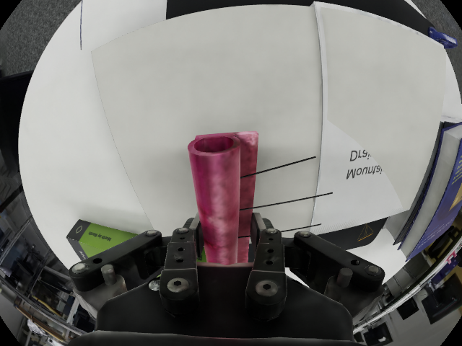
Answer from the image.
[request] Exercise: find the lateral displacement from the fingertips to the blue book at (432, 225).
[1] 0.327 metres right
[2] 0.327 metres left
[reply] [1]
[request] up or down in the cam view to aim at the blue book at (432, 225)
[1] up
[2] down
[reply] [2]
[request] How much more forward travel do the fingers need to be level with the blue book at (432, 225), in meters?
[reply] 0.012 metres
